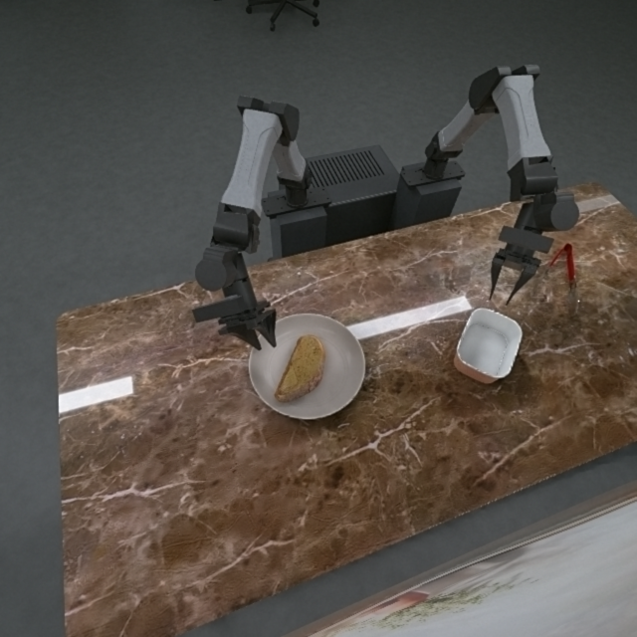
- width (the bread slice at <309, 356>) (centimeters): 8.0
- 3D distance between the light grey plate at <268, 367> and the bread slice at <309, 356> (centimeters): 9.5
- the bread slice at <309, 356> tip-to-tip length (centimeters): 14.8
